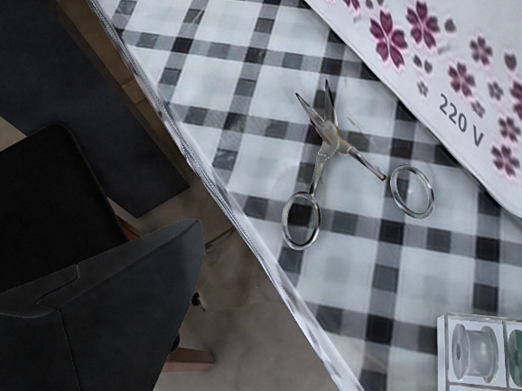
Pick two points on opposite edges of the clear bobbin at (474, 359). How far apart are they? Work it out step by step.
Physical span ≈ 1.6 cm
Endpoints: (473, 376), (477, 330)
Apparent span = sqrt((477 - 473)^2 + (376 - 330)^2) = 46 px
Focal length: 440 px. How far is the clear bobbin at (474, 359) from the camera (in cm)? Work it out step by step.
Depth = focal length * physical span / apparent span = 440 * 1.6 / 46 = 15.3 cm
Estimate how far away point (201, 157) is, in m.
0.21
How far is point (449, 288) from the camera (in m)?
0.18
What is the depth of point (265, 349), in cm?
88.8
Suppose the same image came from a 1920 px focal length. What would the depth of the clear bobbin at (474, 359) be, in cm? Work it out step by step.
Depth = focal length * physical span / apparent span = 1920 * 1.6 / 46 = 66.8 cm
